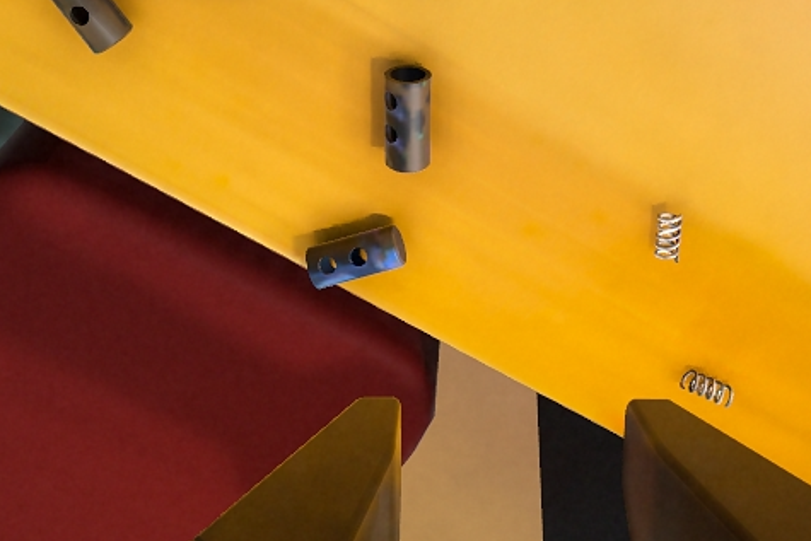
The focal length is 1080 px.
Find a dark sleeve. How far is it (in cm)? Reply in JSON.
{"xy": [400, 137], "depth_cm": 19.3}
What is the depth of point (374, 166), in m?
0.206
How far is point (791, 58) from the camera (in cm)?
19.0
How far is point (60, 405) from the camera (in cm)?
50.7
